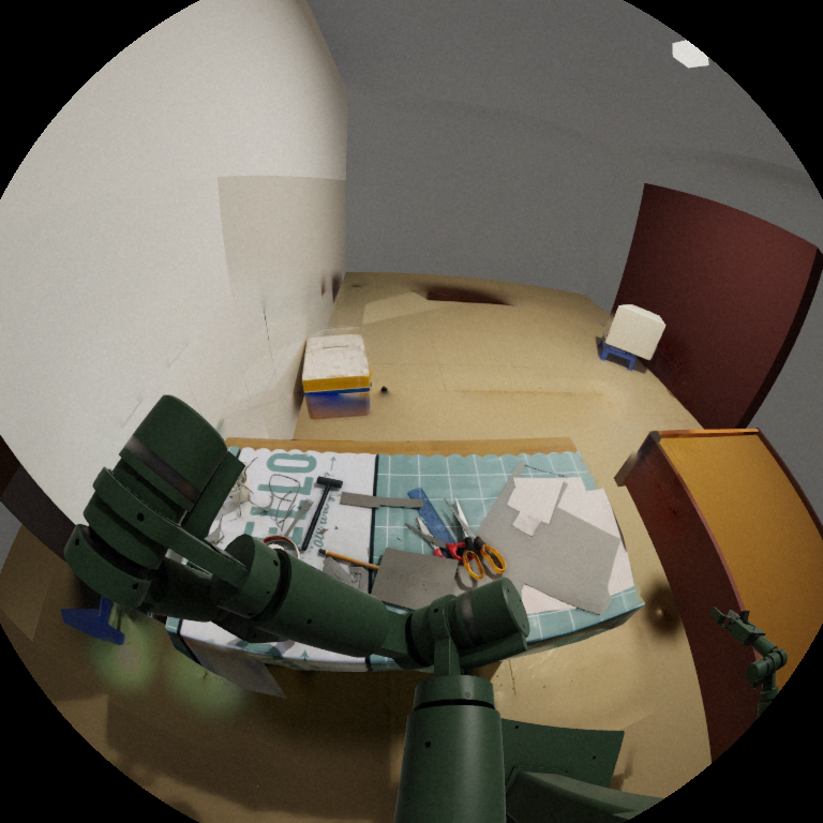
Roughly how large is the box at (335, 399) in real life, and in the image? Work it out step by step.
Actual size ≈ 39.4 cm
Opposite edges: (306, 402), (370, 397)
Apparent size = √((370 - 306)² + (402 - 397)²) = 64 px
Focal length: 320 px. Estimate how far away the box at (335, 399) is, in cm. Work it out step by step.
Depth = focal length · actual size / apparent size = 320 · 39.4 / 64 = 197.0 cm
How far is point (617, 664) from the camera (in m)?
0.858
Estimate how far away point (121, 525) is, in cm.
10.3
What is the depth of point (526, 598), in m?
0.444
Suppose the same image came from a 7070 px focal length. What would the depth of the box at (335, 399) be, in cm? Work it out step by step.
Depth = focal length · actual size / apparent size = 7070 · 39.4 / 64 = 4352.5 cm
